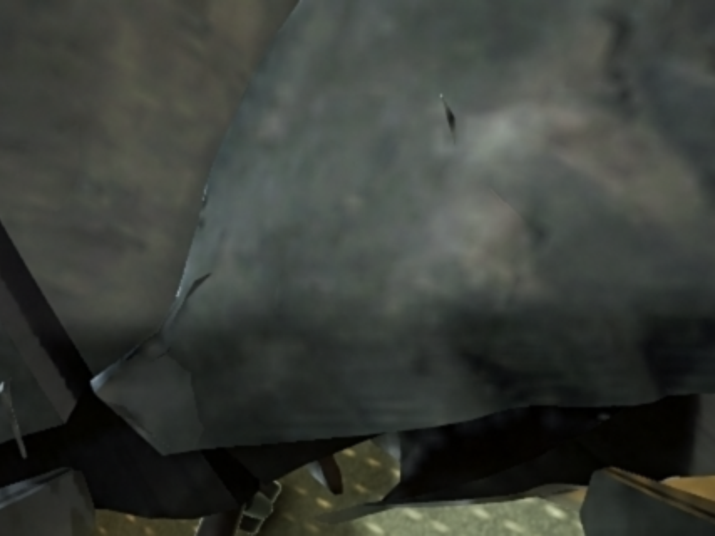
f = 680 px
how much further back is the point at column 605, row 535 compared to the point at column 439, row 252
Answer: Depth difference is 4.0 centimetres.
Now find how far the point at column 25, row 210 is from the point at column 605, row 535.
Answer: Around 8.6 centimetres.
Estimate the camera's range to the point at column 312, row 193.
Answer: That's 6.1 centimetres.
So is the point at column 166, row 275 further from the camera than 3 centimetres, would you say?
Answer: Yes
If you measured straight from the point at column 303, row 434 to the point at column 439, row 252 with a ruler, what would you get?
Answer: Around 2.7 centimetres.
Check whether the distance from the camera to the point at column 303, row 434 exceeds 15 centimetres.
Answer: No
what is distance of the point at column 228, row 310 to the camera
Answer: That's 6.8 centimetres.
